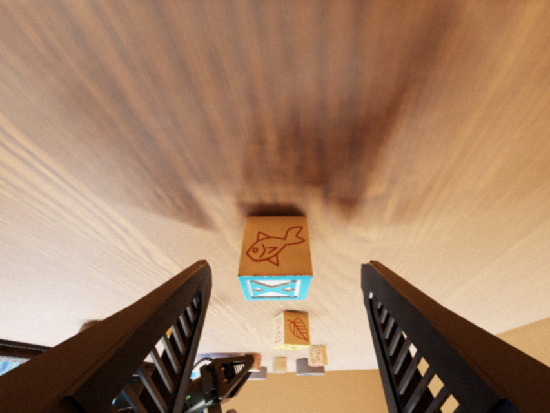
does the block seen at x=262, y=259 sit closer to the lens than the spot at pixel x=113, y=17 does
No
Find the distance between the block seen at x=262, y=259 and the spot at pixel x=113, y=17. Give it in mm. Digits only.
80
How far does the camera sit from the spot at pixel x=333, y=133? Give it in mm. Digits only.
70
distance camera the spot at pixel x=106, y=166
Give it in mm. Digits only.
83
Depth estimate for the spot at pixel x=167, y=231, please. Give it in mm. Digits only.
115
